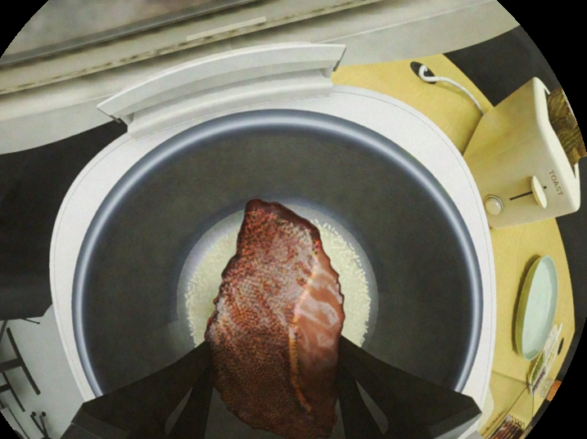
> How should I move, left or right, to get my gripper in line with the toaster at 505,174?
The answer is right.
> Report the depth value at the toaster at 505,174. In millimetres, please.
151 millimeters from the camera.
> Determine the vertical component, in the gripper camera image, of the toaster at 505,174's offset from the gripper's pointing line. In millimetres, please.
Approximately 109 millimeters up.
